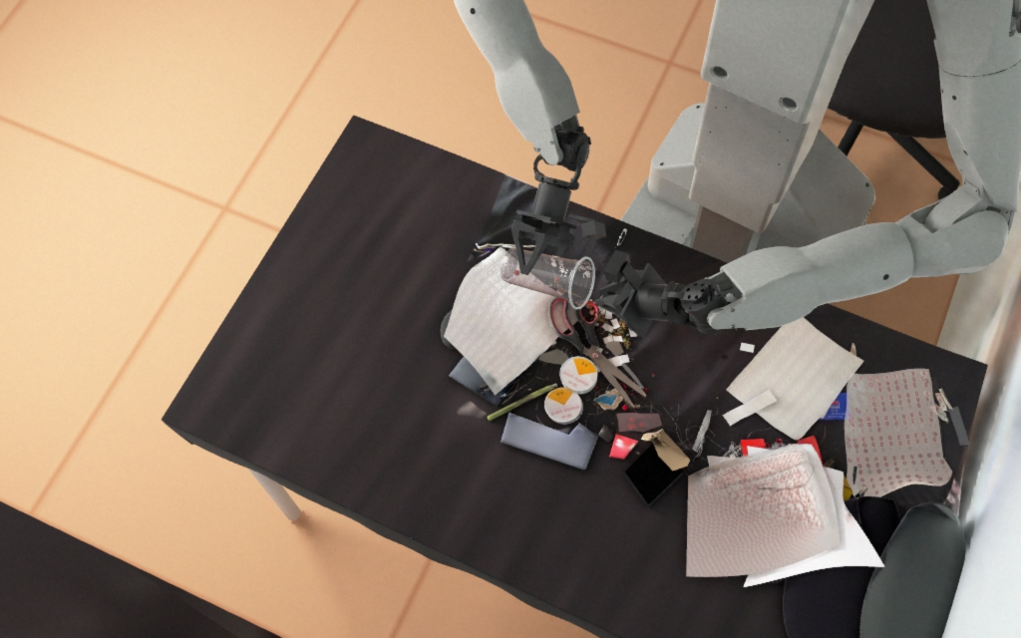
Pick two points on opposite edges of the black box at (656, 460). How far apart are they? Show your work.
Physical span ≈ 10.3 cm
Endpoints: (631, 485), (674, 443)
Apparent span = √((674 − 631)² + (485 − 443)²) = 60 px
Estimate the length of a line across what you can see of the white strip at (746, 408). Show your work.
Physical span ≈ 9.1 cm
Endpoints: (725, 420), (772, 395)
Apparent span = √((772 − 725)² + (420 − 395)²) = 53 px
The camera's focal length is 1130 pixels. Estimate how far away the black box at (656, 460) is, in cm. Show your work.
Distance = focal length × physical span / apparent span = 1130 × 10.3 / 60 = 194.0 cm
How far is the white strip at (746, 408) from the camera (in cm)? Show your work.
Distance = focal length × physical span / apparent span = 1130 × 9.1 / 53 = 194.0 cm
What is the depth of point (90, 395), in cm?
276.6
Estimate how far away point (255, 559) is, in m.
2.587
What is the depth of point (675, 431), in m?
1.914
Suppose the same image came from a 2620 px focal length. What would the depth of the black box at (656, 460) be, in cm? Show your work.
Distance = focal length × physical span / apparent span = 2620 × 10.3 / 60 = 449.8 cm
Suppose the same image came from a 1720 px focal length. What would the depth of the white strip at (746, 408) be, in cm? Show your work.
Distance = focal length × physical span / apparent span = 1720 × 9.1 / 53 = 295.3 cm
